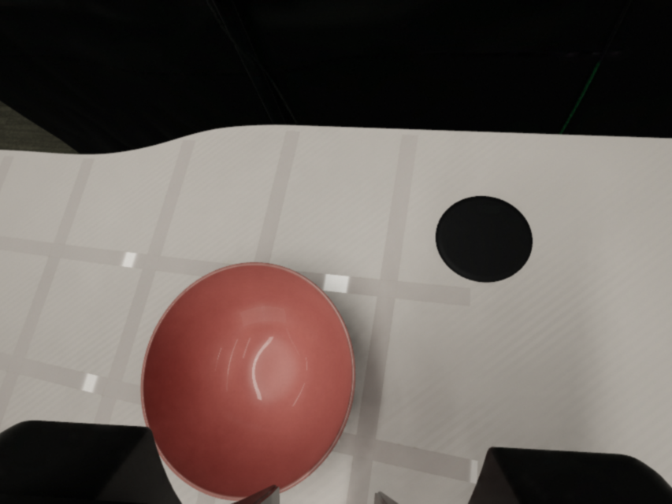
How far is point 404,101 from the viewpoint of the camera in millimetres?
656

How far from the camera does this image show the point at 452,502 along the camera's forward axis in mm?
210

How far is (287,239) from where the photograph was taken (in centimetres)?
27.2

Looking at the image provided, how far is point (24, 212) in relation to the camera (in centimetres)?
31.9

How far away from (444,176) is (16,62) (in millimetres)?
931

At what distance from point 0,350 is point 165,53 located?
55.9 centimetres

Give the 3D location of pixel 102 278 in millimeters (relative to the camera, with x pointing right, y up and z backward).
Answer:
(-184, -21, -287)

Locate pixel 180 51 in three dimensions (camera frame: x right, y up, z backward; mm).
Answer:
(-269, 346, -632)

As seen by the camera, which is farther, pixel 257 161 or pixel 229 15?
pixel 229 15

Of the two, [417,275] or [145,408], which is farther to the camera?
[417,275]

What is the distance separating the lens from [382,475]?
0.720 ft

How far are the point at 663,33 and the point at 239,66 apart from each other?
0.595m

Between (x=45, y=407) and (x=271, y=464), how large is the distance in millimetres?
187

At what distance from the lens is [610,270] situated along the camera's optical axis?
0.764 feet

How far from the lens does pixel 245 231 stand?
0.279 m

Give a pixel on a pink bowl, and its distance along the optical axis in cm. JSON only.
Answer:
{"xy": [239, 351], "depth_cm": 24.7}

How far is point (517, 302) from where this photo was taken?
236mm

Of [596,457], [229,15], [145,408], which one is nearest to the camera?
[596,457]
